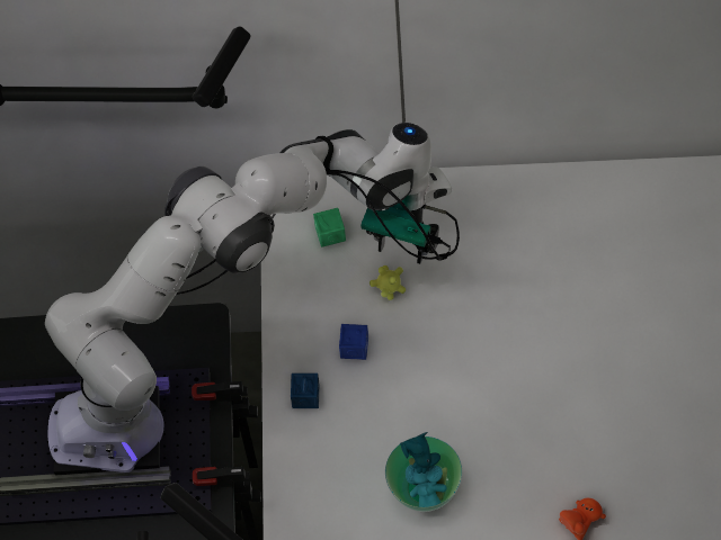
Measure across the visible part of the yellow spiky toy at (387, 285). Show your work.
Physical size: about 6.6 cm
Opposite edges: (387, 266), (387, 298)
Apparent size = 298 - 266 = 32 px
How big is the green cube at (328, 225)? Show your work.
Physical size: about 7.4 cm
Opposite edges: (325, 210), (334, 244)
Apparent size = sqrt((334 - 325)^2 + (244 - 210)^2) = 35 px
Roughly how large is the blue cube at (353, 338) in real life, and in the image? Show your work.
Physical size: about 7.2 cm
Opposite edges: (353, 324), (353, 358)
Apparent size = 358 - 324 = 34 px
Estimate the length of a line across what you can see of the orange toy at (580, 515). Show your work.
Physical size: about 7.9 cm
Opposite edges: (567, 528), (596, 501)
Apparent size = sqrt((596 - 567)^2 + (528 - 501)^2) = 40 px
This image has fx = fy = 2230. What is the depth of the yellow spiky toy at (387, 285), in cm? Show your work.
Distance = focal length * physical size / apparent size = 2230 * 6.6 / 32 = 459.9 cm
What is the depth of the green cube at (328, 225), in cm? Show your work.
Distance = focal length * physical size / apparent size = 2230 * 7.4 / 35 = 471.5 cm
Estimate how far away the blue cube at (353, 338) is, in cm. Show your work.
Distance = focal length * physical size / apparent size = 2230 * 7.2 / 34 = 472.2 cm
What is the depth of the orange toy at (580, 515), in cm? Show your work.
Distance = focal length * physical size / apparent size = 2230 * 7.9 / 40 = 440.4 cm
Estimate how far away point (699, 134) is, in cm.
466.4
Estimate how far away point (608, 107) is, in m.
4.563
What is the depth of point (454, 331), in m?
4.565
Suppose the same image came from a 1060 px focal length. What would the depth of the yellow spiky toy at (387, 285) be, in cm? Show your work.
Distance = focal length * physical size / apparent size = 1060 * 6.6 / 32 = 218.6 cm
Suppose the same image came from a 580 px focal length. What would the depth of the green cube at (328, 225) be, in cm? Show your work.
Distance = focal length * physical size / apparent size = 580 * 7.4 / 35 = 122.6 cm
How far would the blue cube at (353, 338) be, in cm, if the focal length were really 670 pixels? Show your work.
Distance = focal length * physical size / apparent size = 670 * 7.2 / 34 = 141.9 cm
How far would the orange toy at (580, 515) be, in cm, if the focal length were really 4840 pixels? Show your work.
Distance = focal length * physical size / apparent size = 4840 * 7.9 / 40 = 955.9 cm
